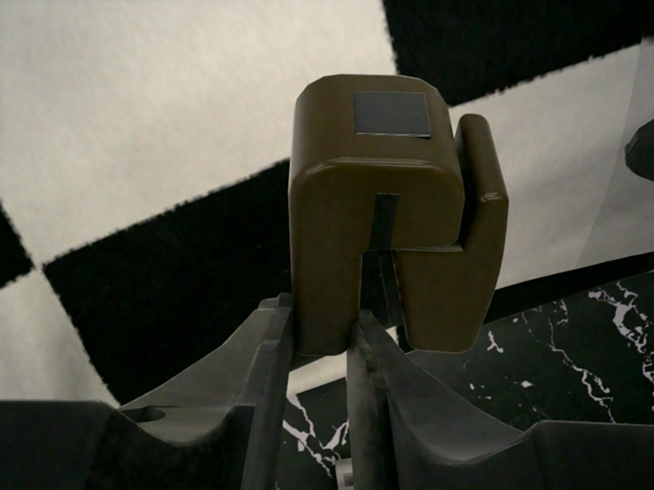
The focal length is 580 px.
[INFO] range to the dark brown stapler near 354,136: 9.7 centimetres.
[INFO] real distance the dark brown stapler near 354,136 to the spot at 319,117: 0.9 centimetres.
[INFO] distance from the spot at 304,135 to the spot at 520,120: 13.2 centimetres.
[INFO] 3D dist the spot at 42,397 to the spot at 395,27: 19.3 centimetres.
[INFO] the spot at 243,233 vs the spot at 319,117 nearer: The spot at 319,117.
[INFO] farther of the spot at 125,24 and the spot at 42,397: The spot at 42,397.
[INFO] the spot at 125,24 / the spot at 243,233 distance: 8.1 centimetres.
